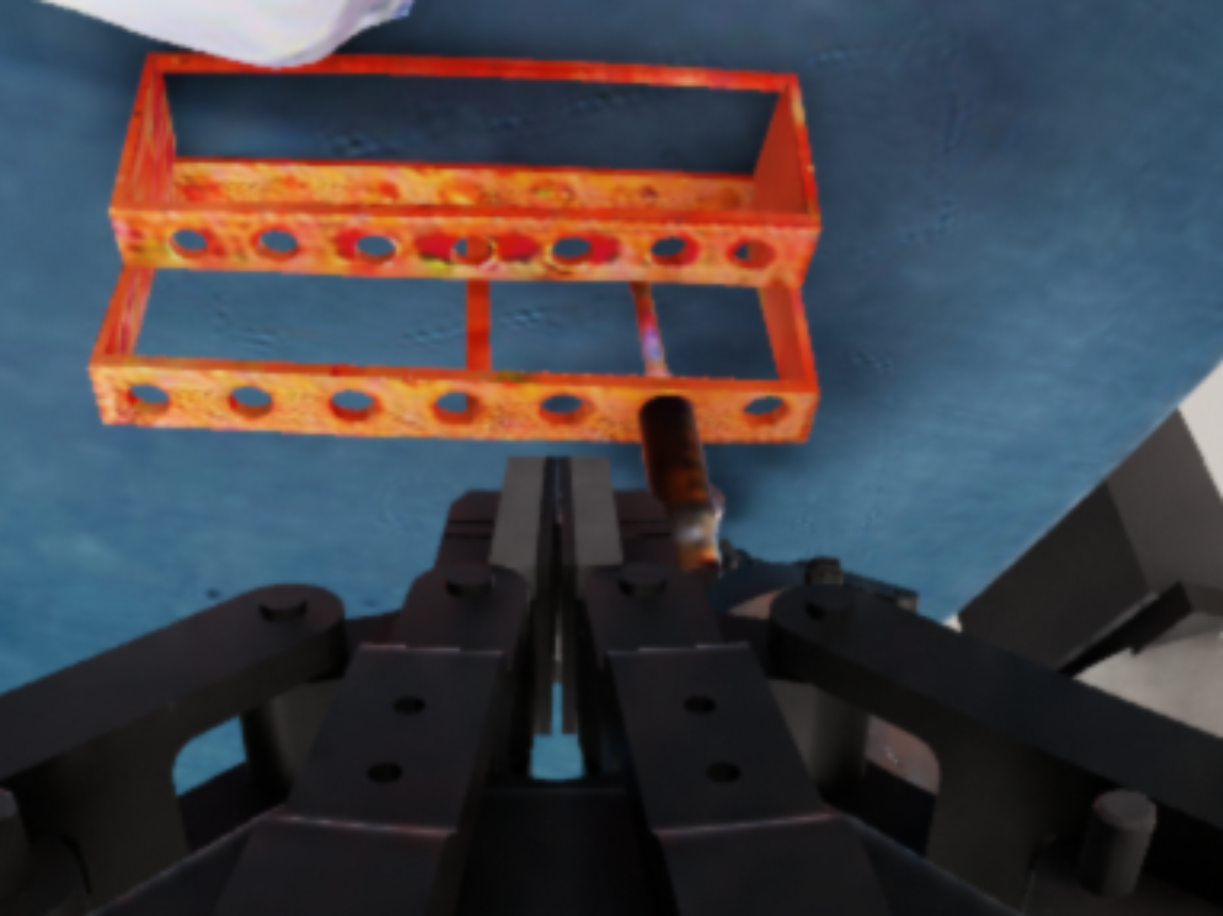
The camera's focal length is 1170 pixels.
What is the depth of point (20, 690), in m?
0.092
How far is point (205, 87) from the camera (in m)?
0.315
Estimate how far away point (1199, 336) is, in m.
0.421
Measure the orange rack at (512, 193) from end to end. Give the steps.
Actual size ≈ 17.8 cm
Edges: (118, 238), (810, 257)
Apparent size = √((810 - 118)² + (257 - 238)²) = 692 px
